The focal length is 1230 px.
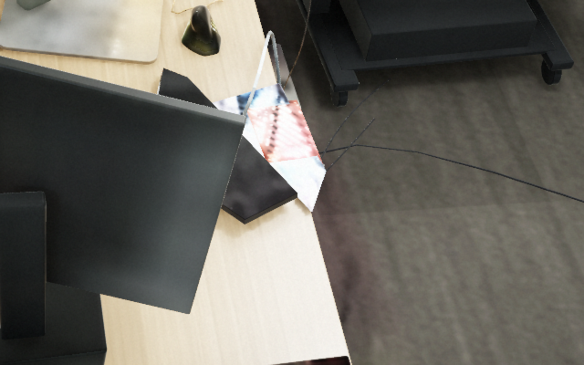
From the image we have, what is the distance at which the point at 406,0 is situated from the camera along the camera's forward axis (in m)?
3.244

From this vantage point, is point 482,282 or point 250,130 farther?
point 482,282

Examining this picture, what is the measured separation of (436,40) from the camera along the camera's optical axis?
3.219m

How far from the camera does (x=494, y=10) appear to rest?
3267 mm

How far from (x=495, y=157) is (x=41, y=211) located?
190.7 cm

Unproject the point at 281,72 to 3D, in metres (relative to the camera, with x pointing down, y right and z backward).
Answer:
(-0.290, -0.028, -3.247)

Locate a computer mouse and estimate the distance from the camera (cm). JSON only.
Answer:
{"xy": [201, 18], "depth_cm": 221.0}

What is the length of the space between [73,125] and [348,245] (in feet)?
5.166

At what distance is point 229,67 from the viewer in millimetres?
2223

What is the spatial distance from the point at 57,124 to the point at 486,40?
2.033 meters

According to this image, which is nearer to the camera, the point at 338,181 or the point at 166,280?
the point at 166,280

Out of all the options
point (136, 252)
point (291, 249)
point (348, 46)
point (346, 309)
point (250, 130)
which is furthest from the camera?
point (348, 46)

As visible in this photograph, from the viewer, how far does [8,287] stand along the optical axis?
5.240 ft

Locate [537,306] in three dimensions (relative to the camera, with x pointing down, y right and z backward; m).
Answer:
(0.291, 0.577, -2.899)

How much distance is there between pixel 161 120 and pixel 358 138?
180.1cm

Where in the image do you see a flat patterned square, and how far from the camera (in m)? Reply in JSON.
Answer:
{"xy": [276, 139], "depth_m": 2.103}

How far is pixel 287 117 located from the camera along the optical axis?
2142 millimetres

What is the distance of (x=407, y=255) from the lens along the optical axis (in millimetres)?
2943

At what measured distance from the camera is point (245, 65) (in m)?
2.234
